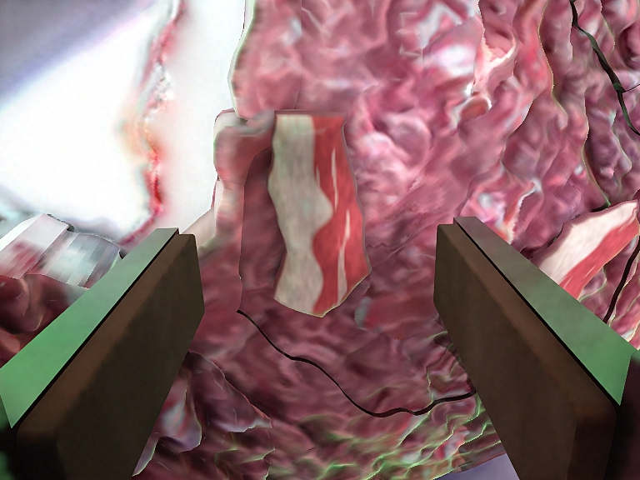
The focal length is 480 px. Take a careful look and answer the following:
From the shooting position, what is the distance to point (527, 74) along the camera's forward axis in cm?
12.6

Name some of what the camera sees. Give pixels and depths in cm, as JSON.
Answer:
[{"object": "meat slice", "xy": [309, 162], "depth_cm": 11.0}]

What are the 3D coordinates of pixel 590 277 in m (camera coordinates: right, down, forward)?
(0.082, 0.012, 0.145)

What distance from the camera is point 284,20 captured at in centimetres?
10.5

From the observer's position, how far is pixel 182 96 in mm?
140

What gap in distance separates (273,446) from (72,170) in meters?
0.107

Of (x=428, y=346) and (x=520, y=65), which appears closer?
(x=520, y=65)

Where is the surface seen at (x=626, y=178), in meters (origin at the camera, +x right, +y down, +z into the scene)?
(0.101, -0.020, 0.157)

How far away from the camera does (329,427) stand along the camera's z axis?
0.520 ft

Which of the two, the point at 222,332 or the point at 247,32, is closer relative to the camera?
the point at 247,32

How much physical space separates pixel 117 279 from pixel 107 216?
0.311ft

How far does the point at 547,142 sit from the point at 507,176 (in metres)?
0.017

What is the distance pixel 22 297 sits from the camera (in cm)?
10.5

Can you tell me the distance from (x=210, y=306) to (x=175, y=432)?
0.036 m

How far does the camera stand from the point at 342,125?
10.9 centimetres

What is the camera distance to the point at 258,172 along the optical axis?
0.119m

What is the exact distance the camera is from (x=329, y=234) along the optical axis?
0.384 ft

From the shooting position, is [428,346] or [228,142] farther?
[428,346]
